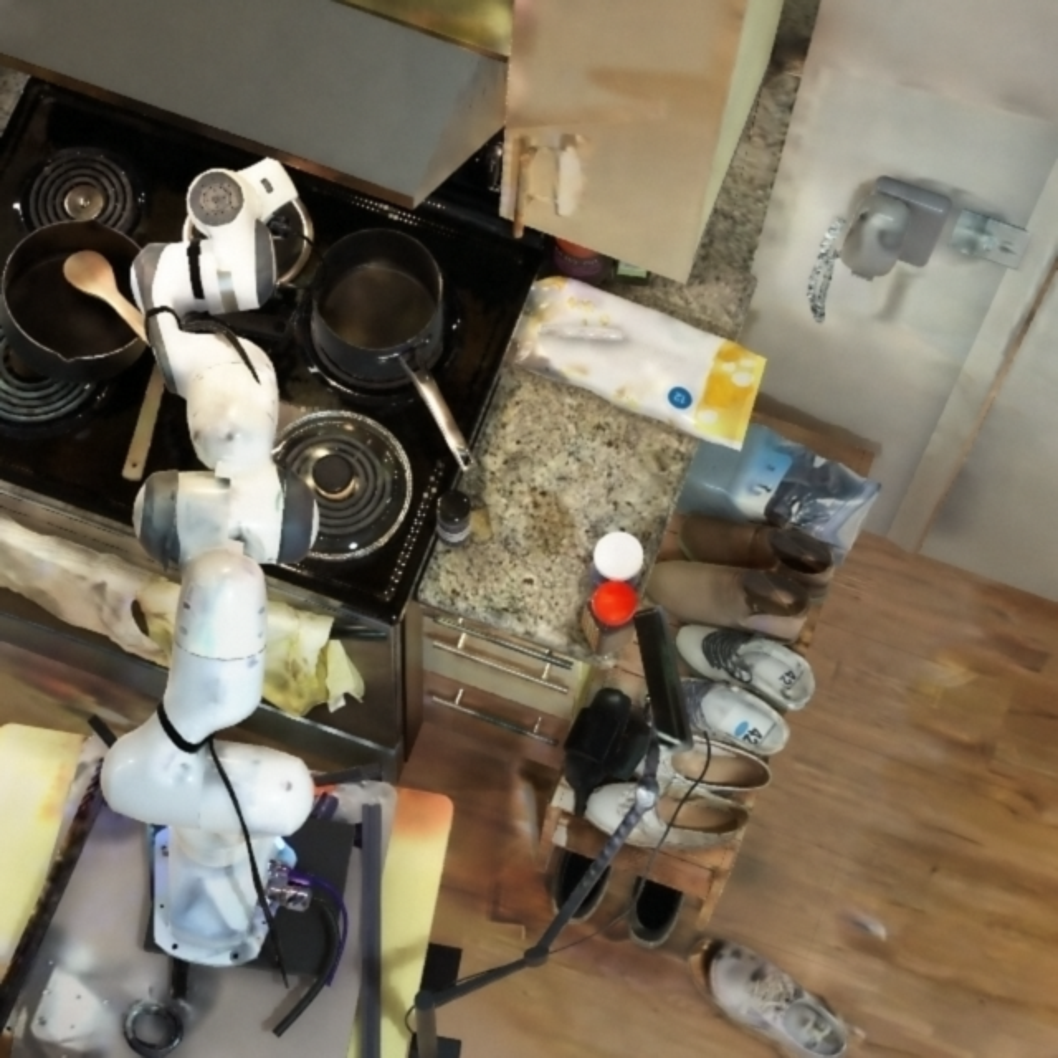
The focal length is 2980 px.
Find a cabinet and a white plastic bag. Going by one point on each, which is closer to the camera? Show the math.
Cabinet: at (589, 179), depth: about 337.2 cm
White plastic bag: at (680, 362), depth: about 406.9 cm
Comparison: 337.2 < 406.9
Closer: cabinet
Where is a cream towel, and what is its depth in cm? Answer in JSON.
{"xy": [45, 561], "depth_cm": 401.3}
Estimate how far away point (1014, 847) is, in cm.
479.3
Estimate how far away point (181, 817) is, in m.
3.567
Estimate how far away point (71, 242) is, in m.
4.050
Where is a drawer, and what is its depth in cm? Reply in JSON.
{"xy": [443, 698], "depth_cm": 447.3}
